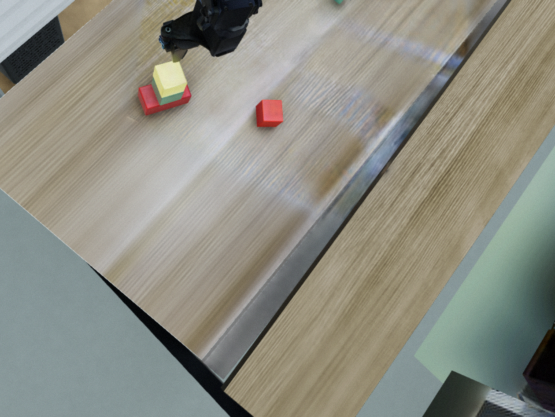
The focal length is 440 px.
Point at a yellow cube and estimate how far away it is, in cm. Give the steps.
Position in the image: (177, 82)
Endpoints: (165, 63), (174, 94)
Span in the image = √((174 − 165)² + (94 − 63)²) = 32 px
Real span ≈ 3.9 cm
Distance = focal length × real span / span in the image = 440 × 3.9 / 32 = 53.6 cm
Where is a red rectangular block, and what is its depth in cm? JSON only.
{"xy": [147, 101], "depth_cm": 55.7}
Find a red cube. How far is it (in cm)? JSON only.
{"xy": [274, 116], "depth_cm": 60.4}
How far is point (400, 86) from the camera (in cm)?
70.1
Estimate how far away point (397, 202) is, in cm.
52.8
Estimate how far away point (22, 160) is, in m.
0.54
